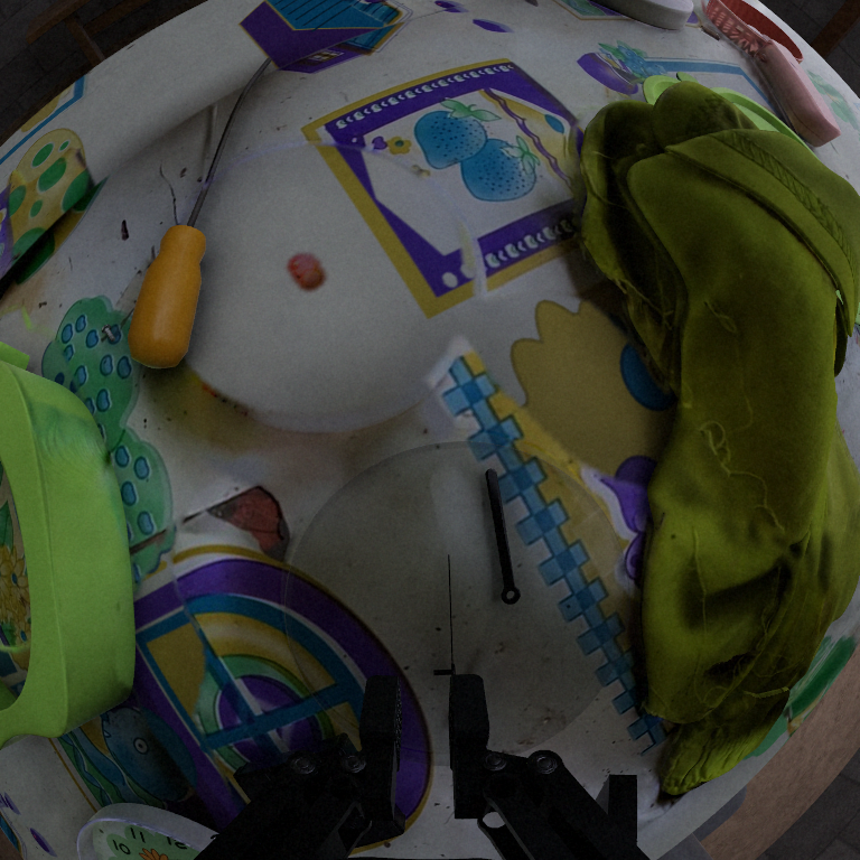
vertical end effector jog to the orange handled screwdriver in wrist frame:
Up: 96 mm.
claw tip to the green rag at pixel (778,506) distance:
128 mm.
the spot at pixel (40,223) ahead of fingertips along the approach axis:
100 mm.
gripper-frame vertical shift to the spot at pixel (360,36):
Up: 268 mm.
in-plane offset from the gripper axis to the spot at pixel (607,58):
Right: 109 mm, up: 268 mm.
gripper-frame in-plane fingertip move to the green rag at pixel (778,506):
Right: 119 mm, up: 38 mm.
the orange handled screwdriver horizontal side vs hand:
Left.
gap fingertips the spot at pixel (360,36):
305 mm.
